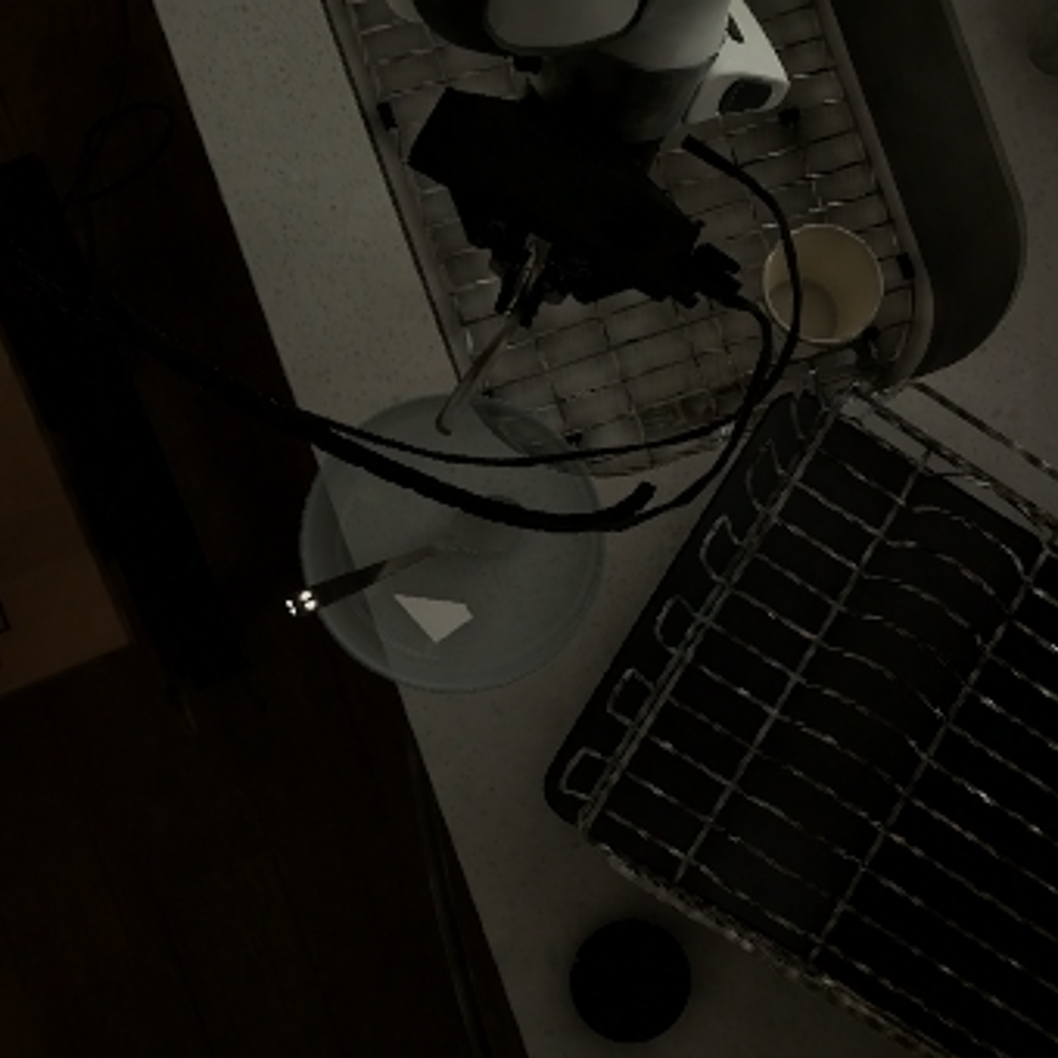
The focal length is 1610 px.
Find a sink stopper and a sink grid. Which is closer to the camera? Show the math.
Sink stopper: pixel (627, 972), depth ≈ 99.2 cm
Sink grid: pixel (785, 116), depth ≈ 129.6 cm
Comparison: 99.2 < 129.6
Closer: sink stopper
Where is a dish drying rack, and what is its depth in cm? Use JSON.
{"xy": [1028, 785], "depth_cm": 98.6}
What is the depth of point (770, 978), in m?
1.031
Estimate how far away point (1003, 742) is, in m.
0.985
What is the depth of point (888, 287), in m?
1.318
